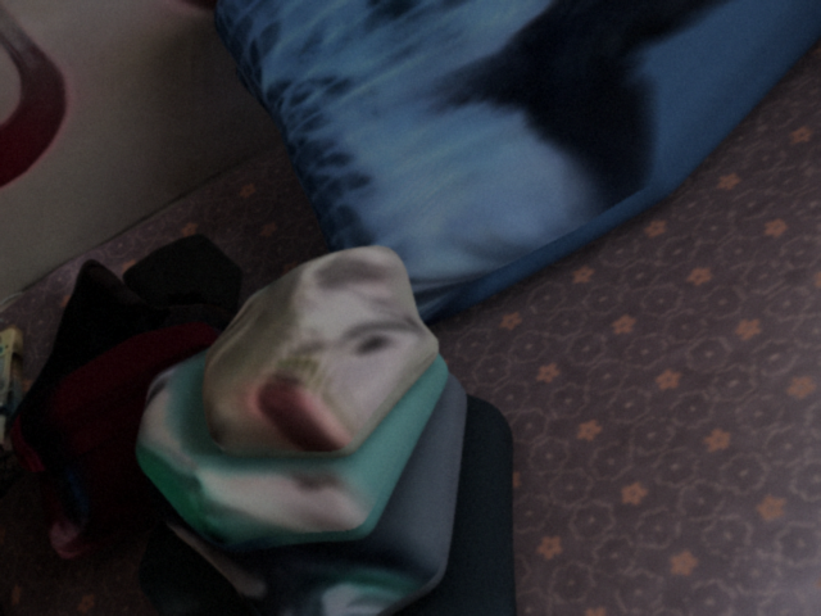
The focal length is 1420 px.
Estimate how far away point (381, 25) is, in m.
1.737
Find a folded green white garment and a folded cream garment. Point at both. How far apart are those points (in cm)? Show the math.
Folded green white garment: at (264, 516), depth ~ 131.2 cm
Folded cream garment: at (305, 321), depth ~ 139.9 cm
Offset in the image plane ~ 18.2 cm
Depth offset = 139.9 - 131.2 = 8.7 cm
Straight-line distance = sqrt(offset in the image plane**2 + depth offset**2) = sqrt(18.2**2 + 8.7**2) = 20.2 cm
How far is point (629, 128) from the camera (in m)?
1.568
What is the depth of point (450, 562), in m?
1.350
